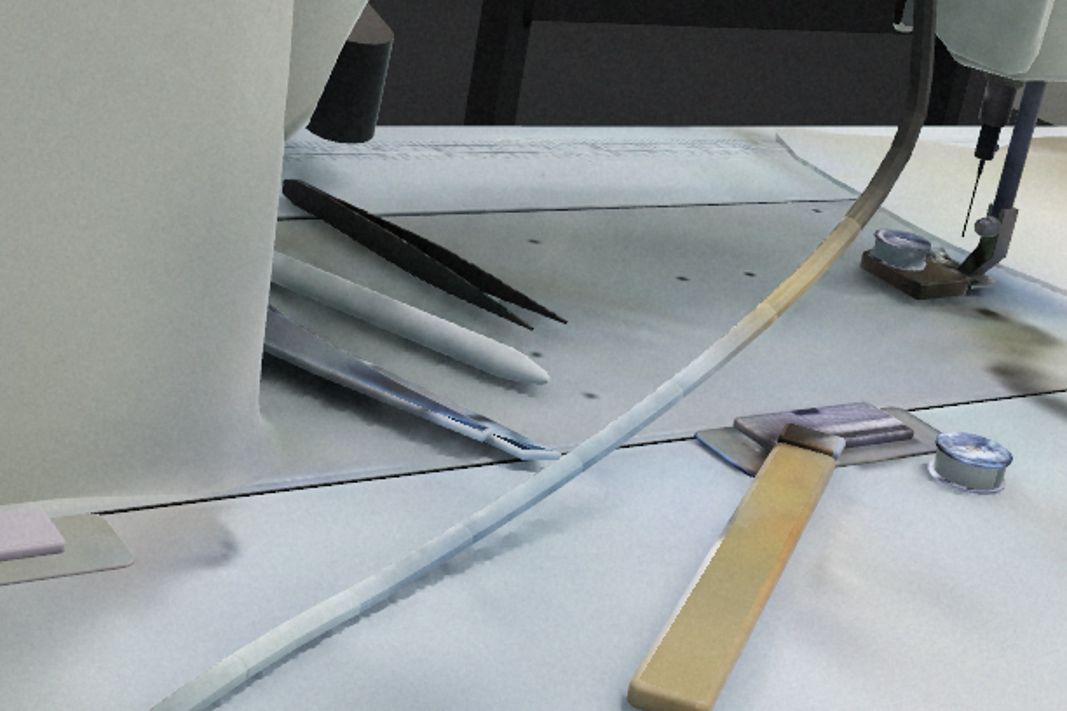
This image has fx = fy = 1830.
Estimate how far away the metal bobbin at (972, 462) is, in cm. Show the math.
True size ≈ 1.9 cm
Edge pixels: (936, 454), (1005, 471)
Apparent size = √((1005 - 936)² + (471 - 454)²) = 71 px
Distance from the camera = focal length × true size / apparent size = 1830 × 1.9 / 71 = 49.0 cm
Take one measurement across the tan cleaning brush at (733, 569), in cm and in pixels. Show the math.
True size ≈ 1.8 cm
Edge pixels: (706, 555), (773, 590)
Apparent size = √((773 - 706)² + (590 - 555)²) = 76 px
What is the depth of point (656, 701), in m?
0.364
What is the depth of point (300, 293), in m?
0.543
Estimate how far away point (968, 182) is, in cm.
77.4
